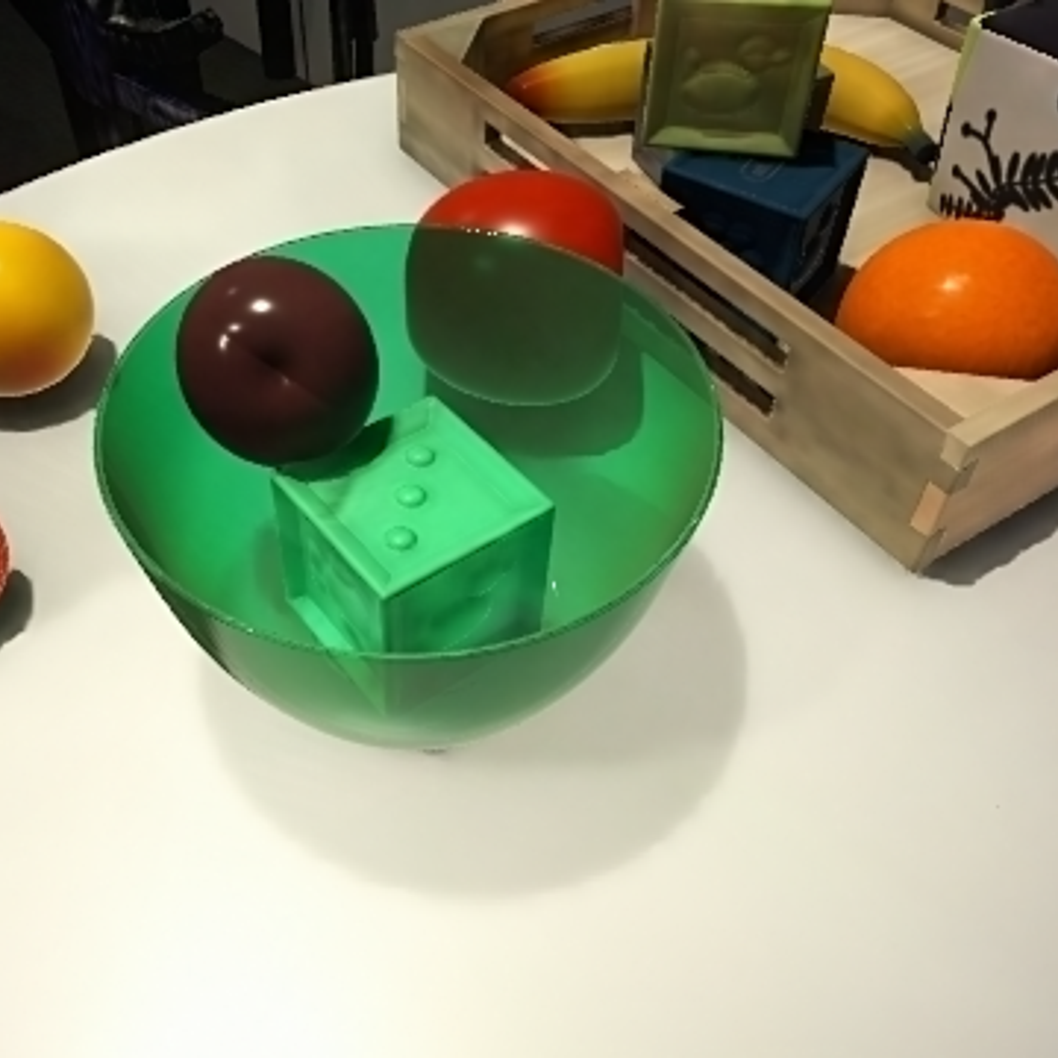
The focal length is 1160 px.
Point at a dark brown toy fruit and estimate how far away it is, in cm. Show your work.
Pixel: (274, 380)
Edges: (277, 256), (277, 467)
Size in the image = 467 - 256 = 211 px
Physical size ≈ 5.4 cm
Distance from the camera = focal length × physical size / size in the image = 1160 × 5.4 / 211 = 29.7 cm
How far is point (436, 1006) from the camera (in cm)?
26.8
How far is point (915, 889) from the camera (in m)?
0.28
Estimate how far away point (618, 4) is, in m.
1.47
